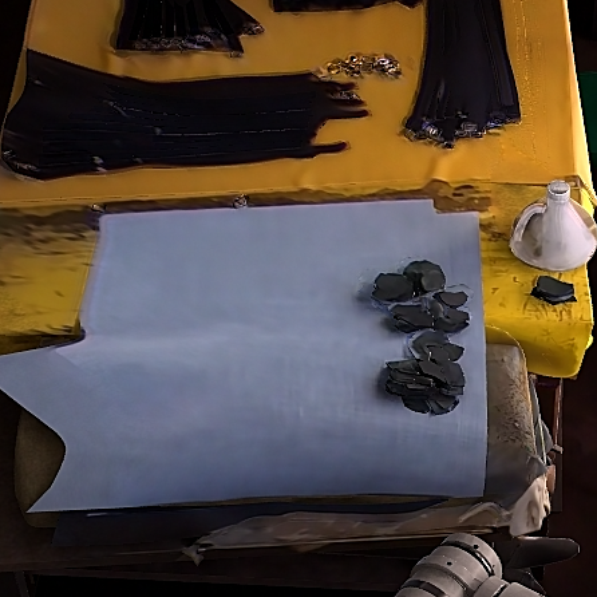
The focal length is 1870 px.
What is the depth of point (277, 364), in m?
3.360
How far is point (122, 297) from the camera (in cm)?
354.9
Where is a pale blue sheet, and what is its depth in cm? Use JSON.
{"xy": [271, 380], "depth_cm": 333.8}
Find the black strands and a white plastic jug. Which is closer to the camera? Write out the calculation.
Black strands: at (470, 46), depth ≈ 392.7 cm
White plastic jug: at (537, 233), depth ≈ 347.7 cm
Compare the depths: 347.7 < 392.7
Answer: white plastic jug
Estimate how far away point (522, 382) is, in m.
3.361
